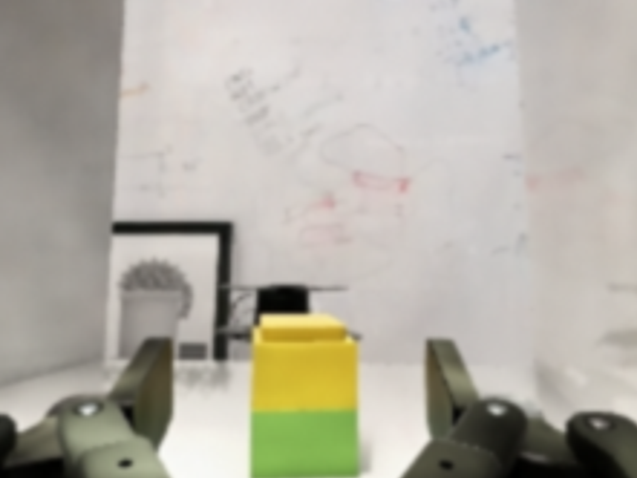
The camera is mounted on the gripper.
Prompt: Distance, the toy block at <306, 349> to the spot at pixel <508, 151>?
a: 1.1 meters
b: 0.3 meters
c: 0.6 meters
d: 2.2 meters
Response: a

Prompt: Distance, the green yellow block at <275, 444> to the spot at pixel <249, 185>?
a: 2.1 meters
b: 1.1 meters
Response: b

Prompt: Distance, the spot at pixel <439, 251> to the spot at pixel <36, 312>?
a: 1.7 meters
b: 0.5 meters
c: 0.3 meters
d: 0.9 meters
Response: d

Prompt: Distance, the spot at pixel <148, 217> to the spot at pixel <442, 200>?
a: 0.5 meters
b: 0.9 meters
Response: a

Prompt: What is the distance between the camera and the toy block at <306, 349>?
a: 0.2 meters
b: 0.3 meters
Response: a

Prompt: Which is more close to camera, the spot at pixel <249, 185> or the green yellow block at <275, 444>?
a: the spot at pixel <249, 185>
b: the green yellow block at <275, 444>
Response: b

